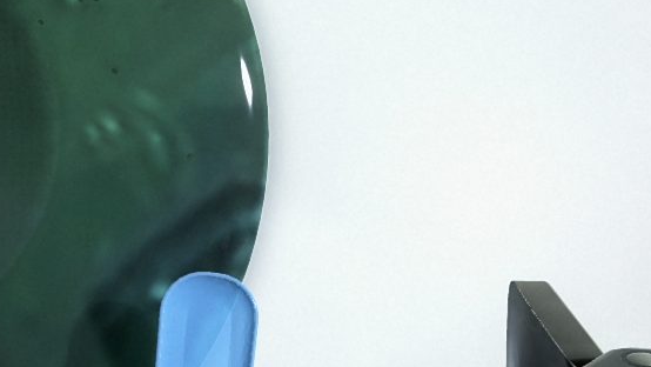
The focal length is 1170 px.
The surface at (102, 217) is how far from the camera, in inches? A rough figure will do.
It's about 13 in away.
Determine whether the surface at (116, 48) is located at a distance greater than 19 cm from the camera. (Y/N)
Y
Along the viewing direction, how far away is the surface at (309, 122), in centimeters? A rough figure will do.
Approximately 36 cm.
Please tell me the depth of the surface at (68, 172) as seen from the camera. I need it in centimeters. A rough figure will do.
Close to 33 cm.
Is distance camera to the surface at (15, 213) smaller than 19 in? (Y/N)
Y
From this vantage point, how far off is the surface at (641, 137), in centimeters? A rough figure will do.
Somewhere near 36 cm.
